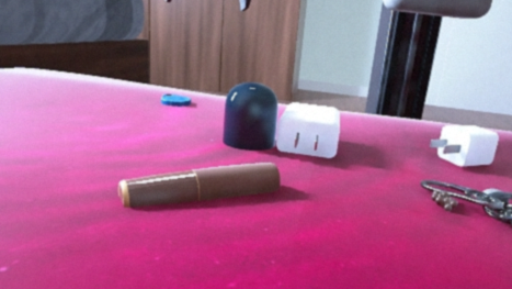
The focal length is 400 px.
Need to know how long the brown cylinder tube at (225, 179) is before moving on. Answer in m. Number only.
0.051

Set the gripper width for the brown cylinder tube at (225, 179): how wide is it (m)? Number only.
0.015

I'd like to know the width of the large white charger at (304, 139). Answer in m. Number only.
0.040

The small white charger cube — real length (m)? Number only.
0.048

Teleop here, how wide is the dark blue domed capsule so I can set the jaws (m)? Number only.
0.035

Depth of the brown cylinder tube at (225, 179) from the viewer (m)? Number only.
0.183

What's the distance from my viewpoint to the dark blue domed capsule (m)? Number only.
0.256

